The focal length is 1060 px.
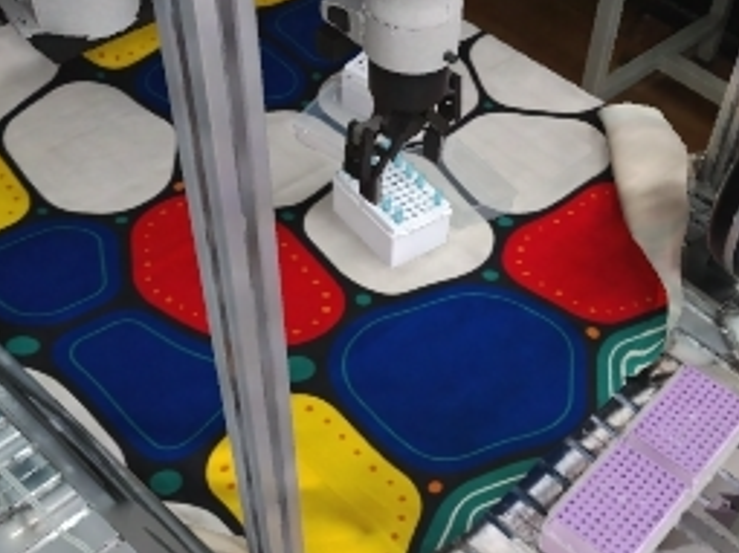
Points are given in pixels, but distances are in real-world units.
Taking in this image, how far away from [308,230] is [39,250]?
28.8 centimetres

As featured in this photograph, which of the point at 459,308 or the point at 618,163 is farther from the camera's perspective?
the point at 618,163

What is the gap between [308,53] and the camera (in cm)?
144.5

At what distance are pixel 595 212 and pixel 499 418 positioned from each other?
333mm

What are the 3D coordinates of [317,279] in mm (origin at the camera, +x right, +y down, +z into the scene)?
(-55, 3, 1159)

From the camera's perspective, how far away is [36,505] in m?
0.862

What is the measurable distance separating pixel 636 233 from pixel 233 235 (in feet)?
2.527

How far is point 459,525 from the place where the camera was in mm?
954

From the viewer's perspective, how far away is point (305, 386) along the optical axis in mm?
1058

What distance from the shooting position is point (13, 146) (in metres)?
1.293

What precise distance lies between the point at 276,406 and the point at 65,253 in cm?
60.9

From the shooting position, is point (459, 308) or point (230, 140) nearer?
point (230, 140)

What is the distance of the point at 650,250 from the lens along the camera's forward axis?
1.165m

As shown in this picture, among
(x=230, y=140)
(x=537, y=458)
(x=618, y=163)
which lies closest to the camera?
(x=230, y=140)

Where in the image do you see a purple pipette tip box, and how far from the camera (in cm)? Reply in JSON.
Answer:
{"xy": [679, 418], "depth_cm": 96.9}

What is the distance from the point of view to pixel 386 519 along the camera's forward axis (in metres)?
0.956

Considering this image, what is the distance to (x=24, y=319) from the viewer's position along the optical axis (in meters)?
1.108

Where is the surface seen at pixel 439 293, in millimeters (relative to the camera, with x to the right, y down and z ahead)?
(76, 19, 1150)
